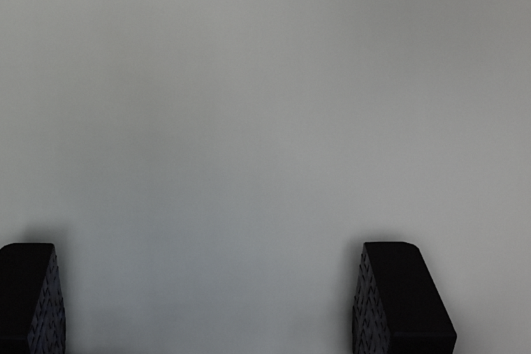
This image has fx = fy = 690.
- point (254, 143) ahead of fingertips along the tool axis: 2 cm.
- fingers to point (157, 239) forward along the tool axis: 1 cm.
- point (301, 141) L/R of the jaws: Right.
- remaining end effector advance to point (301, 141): 2 cm.
